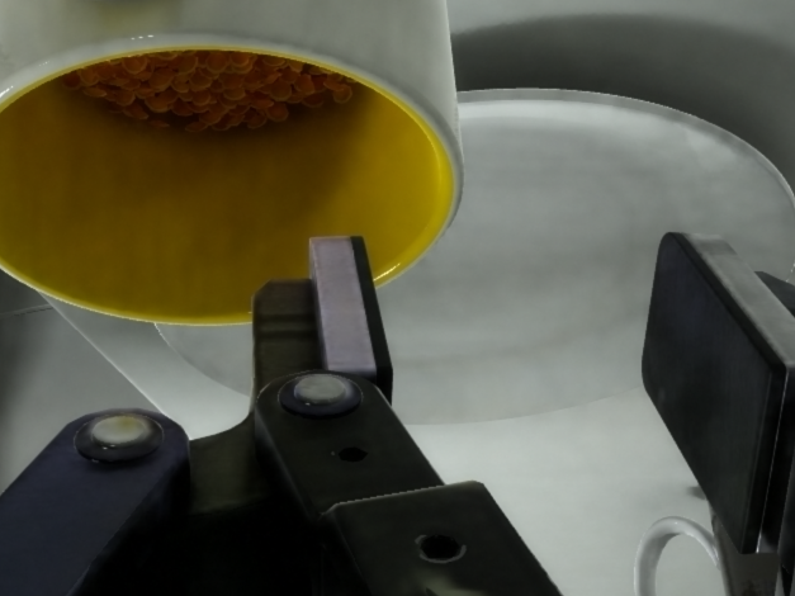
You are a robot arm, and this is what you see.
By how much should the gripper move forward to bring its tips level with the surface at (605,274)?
about 22.8 cm
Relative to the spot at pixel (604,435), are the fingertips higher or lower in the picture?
higher
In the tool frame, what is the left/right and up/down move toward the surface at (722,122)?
right by 9.6 cm; down by 3.9 cm
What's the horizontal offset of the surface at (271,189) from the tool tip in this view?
left by 2.7 cm
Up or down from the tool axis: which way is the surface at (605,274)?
down
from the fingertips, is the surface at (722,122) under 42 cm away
yes
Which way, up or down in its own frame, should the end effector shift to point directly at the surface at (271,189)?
down
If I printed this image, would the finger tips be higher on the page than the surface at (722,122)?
no
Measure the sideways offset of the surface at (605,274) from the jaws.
right by 8.1 cm
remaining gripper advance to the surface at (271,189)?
about 9.0 cm
